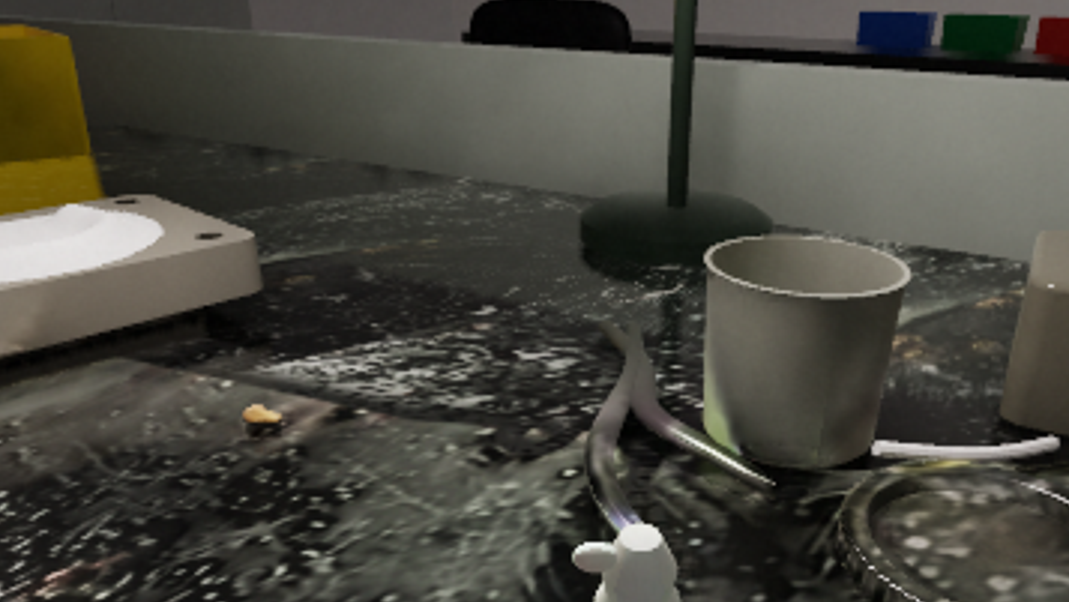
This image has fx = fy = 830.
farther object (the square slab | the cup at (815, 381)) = the square slab
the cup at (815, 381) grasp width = 5 cm
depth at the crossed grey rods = 22 cm
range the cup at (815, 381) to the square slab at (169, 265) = 24 cm
